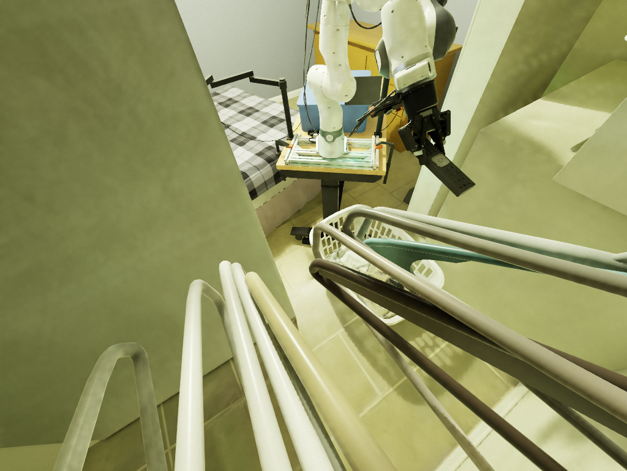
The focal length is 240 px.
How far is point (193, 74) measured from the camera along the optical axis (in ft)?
1.149

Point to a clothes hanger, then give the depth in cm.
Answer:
(577, 270), 8.1 cm

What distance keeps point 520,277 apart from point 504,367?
35.02 inches

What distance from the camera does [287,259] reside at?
1.867 meters

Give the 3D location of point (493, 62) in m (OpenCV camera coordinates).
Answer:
(0.561, -0.538, 0.742)

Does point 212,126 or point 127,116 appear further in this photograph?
point 212,126

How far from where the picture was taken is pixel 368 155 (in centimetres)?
127.5

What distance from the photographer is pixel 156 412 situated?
0.435 ft

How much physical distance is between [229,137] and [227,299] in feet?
6.470

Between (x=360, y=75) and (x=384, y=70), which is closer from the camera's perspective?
(x=384, y=70)

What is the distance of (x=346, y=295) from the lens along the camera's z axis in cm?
17.8

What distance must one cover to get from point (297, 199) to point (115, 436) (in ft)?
5.474

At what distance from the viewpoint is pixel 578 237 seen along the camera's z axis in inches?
22.80

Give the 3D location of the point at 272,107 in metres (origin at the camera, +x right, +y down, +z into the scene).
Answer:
(-0.352, -1.108, 2.055)

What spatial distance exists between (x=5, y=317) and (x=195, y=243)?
335mm

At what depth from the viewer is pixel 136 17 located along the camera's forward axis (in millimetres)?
286

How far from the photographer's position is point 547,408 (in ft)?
2.336

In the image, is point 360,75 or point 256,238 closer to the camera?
point 256,238
